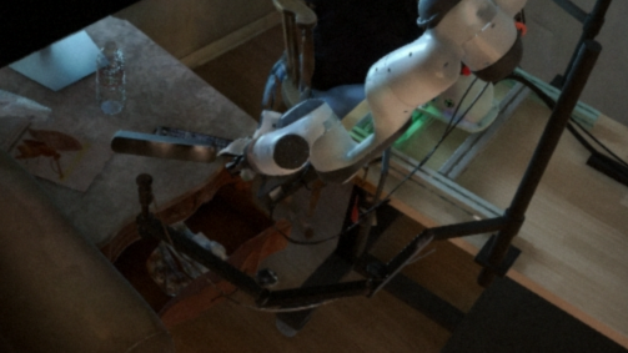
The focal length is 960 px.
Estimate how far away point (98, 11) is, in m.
2.362
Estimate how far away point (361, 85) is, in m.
2.672
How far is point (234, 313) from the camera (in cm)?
262.1
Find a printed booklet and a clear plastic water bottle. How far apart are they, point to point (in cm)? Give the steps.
Printed booklet: at (36, 142), depth ≈ 219.4 cm
Clear plastic water bottle: at (109, 101), depth ≈ 227.1 cm
Offset in the image plane ≈ 17.6 cm
Depth offset = 227.1 - 219.4 = 7.7 cm
Distance = sqrt(offset in the image plane^2 + depth offset^2) = sqrt(17.6^2 + 7.7^2) = 19.2 cm
